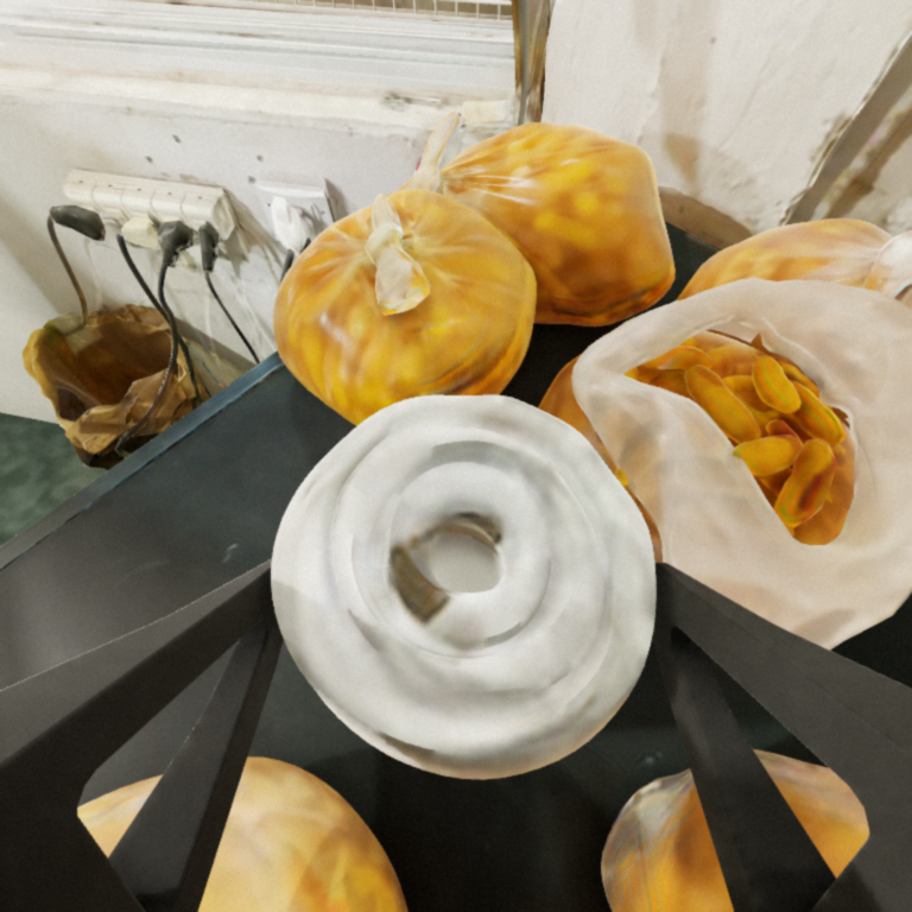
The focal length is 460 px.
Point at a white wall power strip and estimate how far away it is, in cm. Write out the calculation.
Pixel: (144, 201)
Opposite edges: (58, 205), (230, 234)
Size in the image = √((230 - 58)² + (234 - 205)²) = 174 px
True size ≈ 22.1 cm
Distance from the camera = focal length × true size / size in the image = 460 × 22.1 / 174 = 58.4 cm
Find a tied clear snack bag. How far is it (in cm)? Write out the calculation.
Pixel: (574, 189)
Opposite edges: (447, 115), (660, 297)
Size in the image = √((660 - 447)² + (297 - 115)²) = 280 px
True size ≈ 17.1 cm
Distance from the camera = focal length × true size / size in the image = 460 × 17.1 / 280 = 28.1 cm
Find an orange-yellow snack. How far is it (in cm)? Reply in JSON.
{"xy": [805, 486], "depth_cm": 17.8}
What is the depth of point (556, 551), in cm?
10.5
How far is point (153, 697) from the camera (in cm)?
6.9
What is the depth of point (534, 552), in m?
0.104
